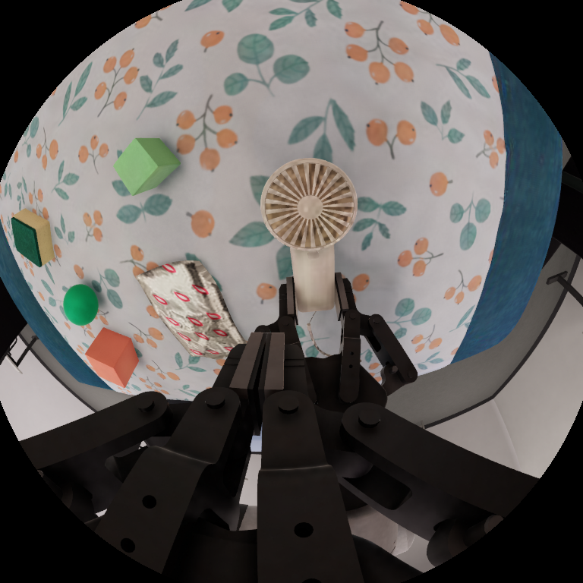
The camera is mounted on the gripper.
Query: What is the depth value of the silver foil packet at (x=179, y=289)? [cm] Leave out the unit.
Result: 22.5
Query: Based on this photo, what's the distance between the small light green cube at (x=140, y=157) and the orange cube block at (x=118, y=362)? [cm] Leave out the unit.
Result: 29.8
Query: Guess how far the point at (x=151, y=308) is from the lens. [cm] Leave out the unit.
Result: 25.1
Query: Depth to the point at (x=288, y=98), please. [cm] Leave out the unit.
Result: 12.4
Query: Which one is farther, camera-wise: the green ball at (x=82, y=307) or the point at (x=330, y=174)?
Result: green ball at (x=82, y=307)
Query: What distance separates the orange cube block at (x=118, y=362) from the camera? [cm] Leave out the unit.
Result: 24.8
